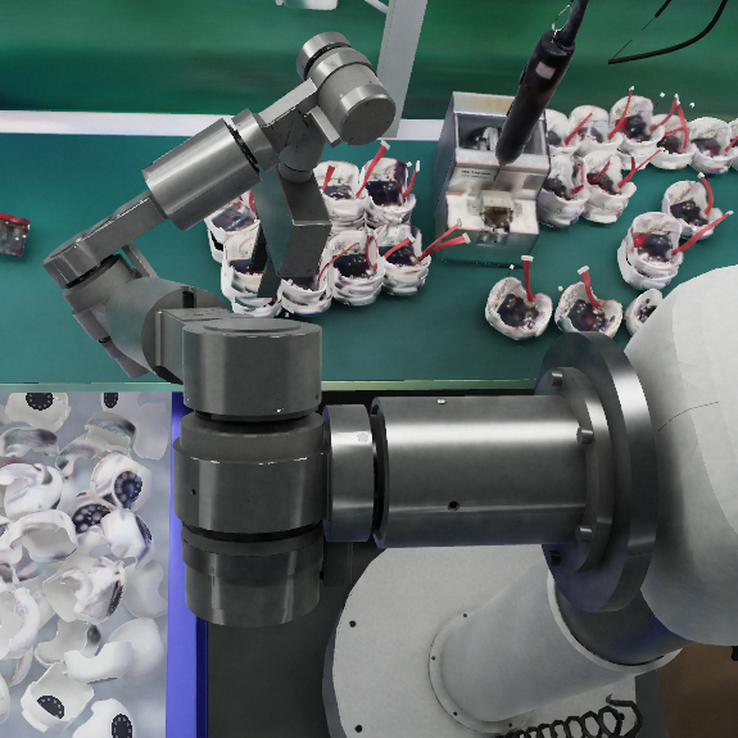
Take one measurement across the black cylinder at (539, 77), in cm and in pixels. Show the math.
Real size ≈ 4.2 cm
Endpoints: (523, 69), (556, 86)
Size in the image = √((556 − 523)² + (86 − 69)²) = 37 px
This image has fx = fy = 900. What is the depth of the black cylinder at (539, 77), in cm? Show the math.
Depth = focal length × real size ÷ size in the image = 900 × 4.2 ÷ 37 = 102.2 cm
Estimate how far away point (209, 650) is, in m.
1.73
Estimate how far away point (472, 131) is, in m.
1.25
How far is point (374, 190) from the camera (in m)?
1.24
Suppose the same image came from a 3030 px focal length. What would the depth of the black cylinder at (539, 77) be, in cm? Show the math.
Depth = focal length × real size ÷ size in the image = 3030 × 4.2 ÷ 37 = 343.9 cm
